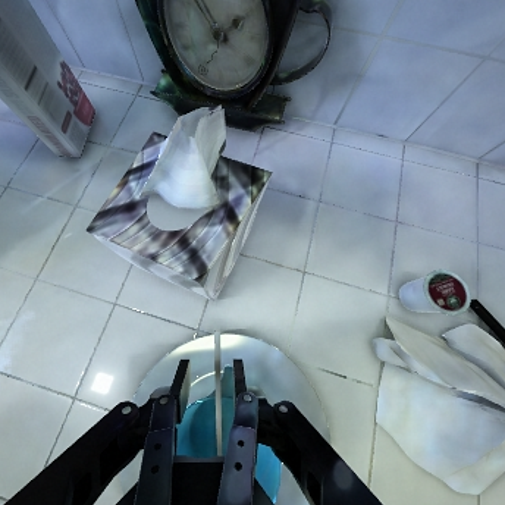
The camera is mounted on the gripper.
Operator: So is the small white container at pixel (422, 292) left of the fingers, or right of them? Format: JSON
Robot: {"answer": "right"}
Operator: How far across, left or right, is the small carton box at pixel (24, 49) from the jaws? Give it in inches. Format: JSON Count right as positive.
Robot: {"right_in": -8.3}
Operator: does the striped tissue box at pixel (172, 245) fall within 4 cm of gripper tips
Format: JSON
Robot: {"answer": false}
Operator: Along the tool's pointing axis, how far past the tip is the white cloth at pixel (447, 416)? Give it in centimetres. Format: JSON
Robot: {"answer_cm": 5.1}
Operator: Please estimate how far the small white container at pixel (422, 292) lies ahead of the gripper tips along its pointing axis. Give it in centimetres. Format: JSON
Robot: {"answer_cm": 8.2}
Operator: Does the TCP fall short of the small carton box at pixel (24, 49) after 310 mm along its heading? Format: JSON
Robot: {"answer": false}
